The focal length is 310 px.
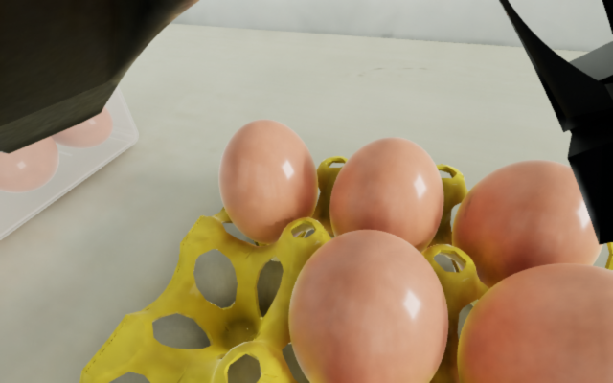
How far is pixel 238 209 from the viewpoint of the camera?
0.381ft

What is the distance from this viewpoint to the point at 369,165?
0.100 meters

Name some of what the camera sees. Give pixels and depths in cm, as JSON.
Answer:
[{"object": "brown egg", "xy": [283, 164], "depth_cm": 11.0}]

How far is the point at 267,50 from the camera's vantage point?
0.414 meters

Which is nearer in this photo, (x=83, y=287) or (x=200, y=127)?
(x=83, y=287)

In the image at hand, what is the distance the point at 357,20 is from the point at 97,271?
0.433 metres

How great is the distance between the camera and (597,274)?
6.3cm

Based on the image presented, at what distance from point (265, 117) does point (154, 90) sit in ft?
0.478

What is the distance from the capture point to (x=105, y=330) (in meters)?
0.134

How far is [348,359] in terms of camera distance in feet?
0.212

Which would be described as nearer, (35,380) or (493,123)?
(35,380)

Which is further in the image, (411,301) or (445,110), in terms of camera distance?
(445,110)

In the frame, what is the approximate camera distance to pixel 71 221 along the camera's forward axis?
0.185 meters

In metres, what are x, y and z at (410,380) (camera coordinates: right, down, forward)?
(0.022, 0.041, 0.066)

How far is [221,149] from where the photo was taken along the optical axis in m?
0.237

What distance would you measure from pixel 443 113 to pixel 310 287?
0.242 meters

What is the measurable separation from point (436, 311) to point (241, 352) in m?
0.048

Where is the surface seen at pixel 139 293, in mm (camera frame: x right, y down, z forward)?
(-80, 49, 147)
